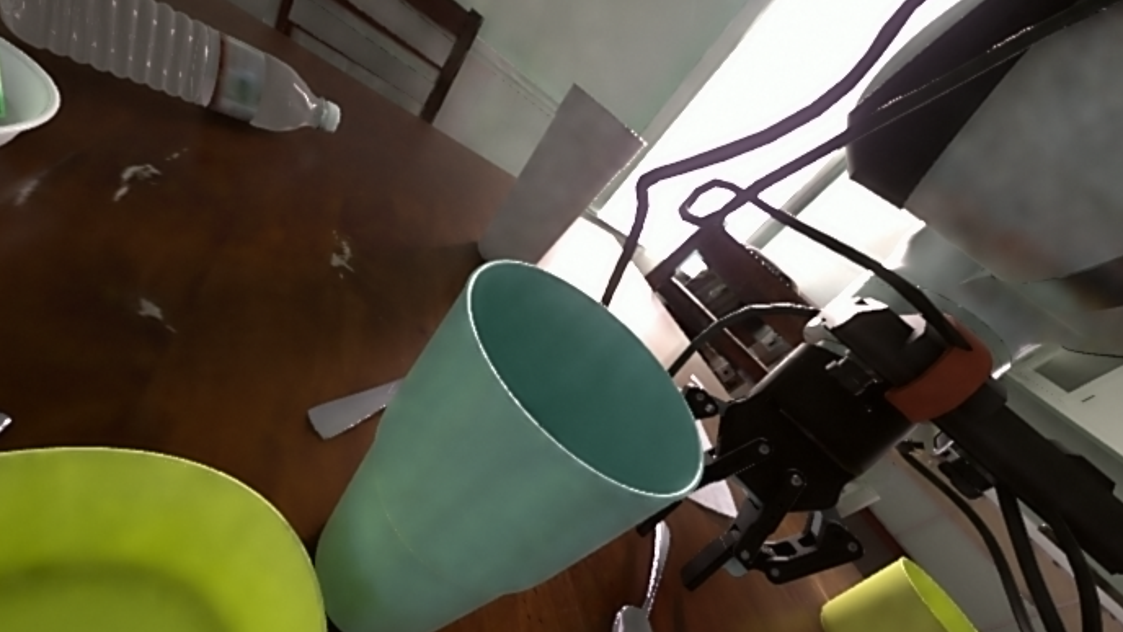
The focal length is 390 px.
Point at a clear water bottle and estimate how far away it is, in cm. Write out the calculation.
Position in the image: (178, 62)
Edge pixels: (137, 83), (172, 10)
Apparent size = sqrt((172 - 137)^2 + (83 - 10)^2) = 81 px
Real size: about 5.9 cm
Depth = focal length * real size / apparent size = 390 * 5.9 / 81 = 28.4 cm
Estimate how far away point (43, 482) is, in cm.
10.4
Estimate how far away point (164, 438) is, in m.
0.158
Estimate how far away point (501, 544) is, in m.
0.095
